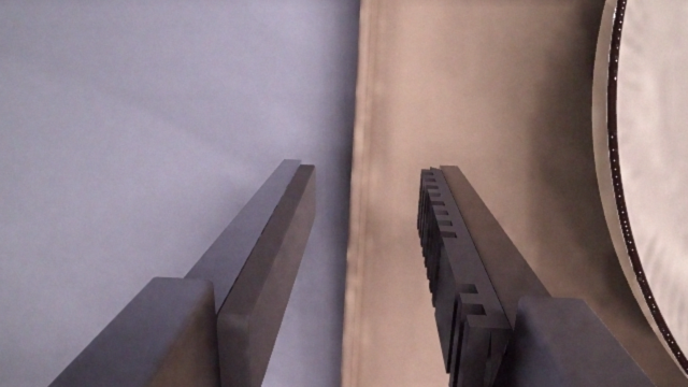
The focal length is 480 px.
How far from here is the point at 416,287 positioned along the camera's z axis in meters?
0.119

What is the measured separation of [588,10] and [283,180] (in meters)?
0.092

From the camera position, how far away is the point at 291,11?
0.113 meters

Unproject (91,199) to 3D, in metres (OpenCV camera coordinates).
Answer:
(-0.057, 0.001, 0.109)

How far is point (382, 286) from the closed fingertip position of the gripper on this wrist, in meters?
0.031

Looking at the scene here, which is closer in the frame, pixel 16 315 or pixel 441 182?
pixel 441 182

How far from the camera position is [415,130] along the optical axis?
11.7cm

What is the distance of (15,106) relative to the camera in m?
0.105

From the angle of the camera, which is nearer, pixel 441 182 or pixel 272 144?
pixel 441 182

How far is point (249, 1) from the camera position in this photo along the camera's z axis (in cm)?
11.1

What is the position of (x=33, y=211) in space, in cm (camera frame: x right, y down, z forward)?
(-6.9, 0.4, 10.7)

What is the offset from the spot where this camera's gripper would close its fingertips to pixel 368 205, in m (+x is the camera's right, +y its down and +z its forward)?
(0.001, 0.003, 0.016)

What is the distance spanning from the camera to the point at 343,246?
118 millimetres

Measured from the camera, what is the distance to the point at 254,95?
113 mm

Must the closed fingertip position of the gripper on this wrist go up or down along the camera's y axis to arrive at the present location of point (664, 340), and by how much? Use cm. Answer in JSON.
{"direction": "down", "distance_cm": 2.9}

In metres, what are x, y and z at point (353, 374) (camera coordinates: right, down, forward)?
(0.002, 0.041, 0.108)

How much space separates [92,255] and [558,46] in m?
0.122

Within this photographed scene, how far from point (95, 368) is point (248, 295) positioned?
0.060 ft

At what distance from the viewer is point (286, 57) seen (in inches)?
4.46

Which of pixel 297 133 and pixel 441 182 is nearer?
pixel 441 182

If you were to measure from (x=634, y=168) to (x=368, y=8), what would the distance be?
6.7 cm

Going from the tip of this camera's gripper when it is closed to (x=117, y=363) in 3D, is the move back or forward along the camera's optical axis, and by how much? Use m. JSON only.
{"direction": "back", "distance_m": 0.065}

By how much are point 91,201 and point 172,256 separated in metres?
0.021

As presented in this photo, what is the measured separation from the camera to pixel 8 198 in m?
0.106

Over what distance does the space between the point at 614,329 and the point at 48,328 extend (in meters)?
0.140
